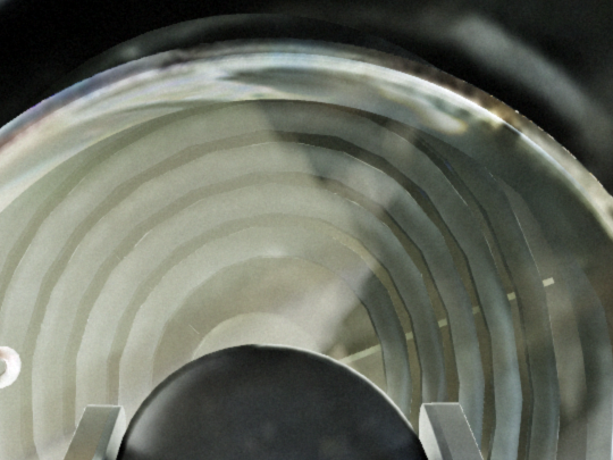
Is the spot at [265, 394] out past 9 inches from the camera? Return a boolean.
False
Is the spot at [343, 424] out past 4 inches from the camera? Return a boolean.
True
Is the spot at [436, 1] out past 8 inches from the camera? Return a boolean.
True
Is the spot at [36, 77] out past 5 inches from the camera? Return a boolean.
True
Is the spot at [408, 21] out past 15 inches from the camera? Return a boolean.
False
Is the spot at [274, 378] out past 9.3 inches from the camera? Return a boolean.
False
